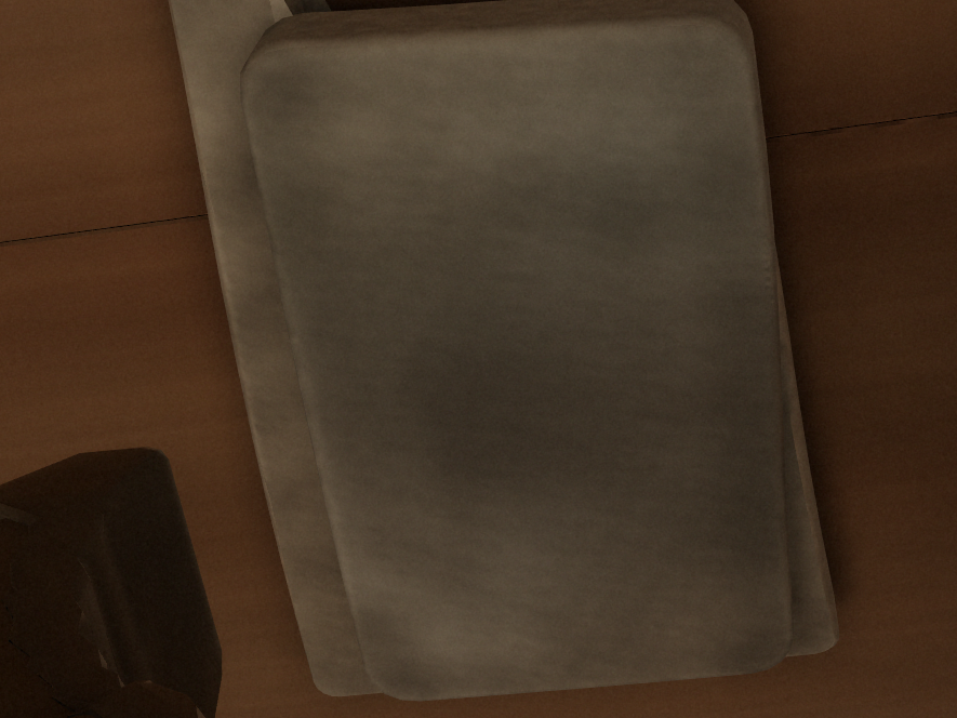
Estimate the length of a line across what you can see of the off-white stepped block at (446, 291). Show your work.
Real span ≈ 6.8 cm
Endpoints: (228, 323), (775, 244)
Span in the image = √((775 − 228)² + (323 − 244)²) = 553 px
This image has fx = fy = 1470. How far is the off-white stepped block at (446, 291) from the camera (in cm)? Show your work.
Distance from the camera = focal length × real span / span in the image = 1470 × 6.8 / 553 = 18.1 cm
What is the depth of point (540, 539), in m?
0.18
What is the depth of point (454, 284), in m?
0.17
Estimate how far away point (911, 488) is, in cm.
20.7
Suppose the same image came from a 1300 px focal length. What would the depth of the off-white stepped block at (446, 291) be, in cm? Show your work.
Distance from the camera = focal length × real span / span in the image = 1300 × 6.8 / 553 = 16.0 cm
